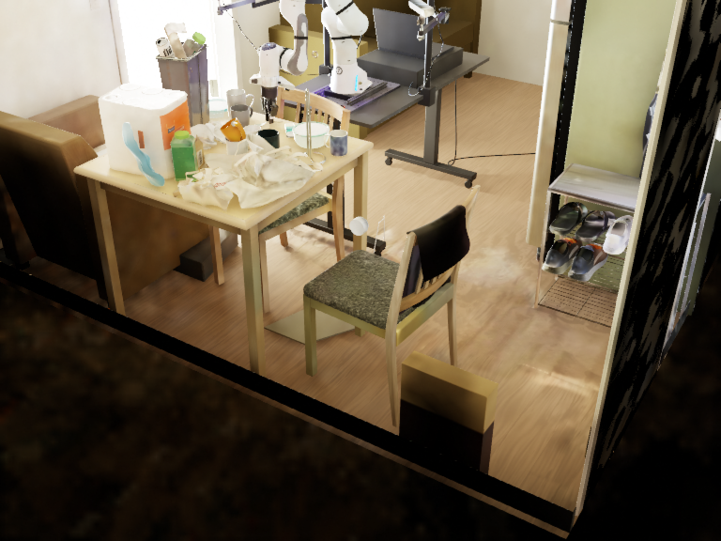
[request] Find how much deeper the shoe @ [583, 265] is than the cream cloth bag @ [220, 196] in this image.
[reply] 0.61 metres
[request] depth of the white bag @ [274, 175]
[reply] 3.27 metres
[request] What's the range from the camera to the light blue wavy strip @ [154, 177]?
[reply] 3.27 metres
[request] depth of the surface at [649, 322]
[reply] 3.01 metres
